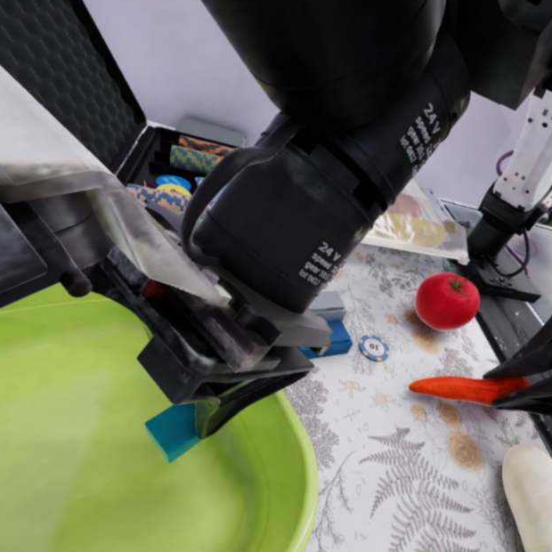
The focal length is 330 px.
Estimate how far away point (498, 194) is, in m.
0.49
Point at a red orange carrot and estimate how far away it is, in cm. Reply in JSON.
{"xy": [438, 385], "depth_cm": 35.4}
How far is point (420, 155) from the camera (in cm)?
12.2
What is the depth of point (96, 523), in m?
0.21
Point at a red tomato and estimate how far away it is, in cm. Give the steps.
Position in the image: (461, 299)
Opposite edges: (414, 301), (479, 301)
Span in pixels = 479 − 414 = 65 px
Physical span ≈ 8.0 cm
Distance from the camera = focal length × physical span / span in pixels = 330 × 8.0 / 65 = 40.6 cm
